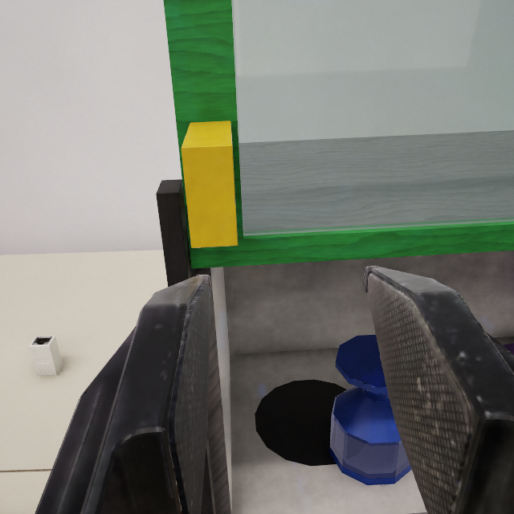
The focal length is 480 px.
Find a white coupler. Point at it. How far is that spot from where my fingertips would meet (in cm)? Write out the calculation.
Where the fingertips would meet: at (287, 282), depth ≈ 10.8 cm
White coupler: at (48, 355), depth ≈ 45.2 cm
Ahead = object depth − fingertip depth = 45.2 − 10.8 = 34.4 cm
Right of the fingertips ≈ -20.2 cm
Down from the fingertips ≈ 8.7 cm
Straight-line distance = √(ahead² + right² + down²) = √(34.4² + (-20.2)² + 8.7²) = 40.8 cm
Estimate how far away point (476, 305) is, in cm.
34.7
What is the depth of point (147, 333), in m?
0.07
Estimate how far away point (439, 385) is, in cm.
6.6
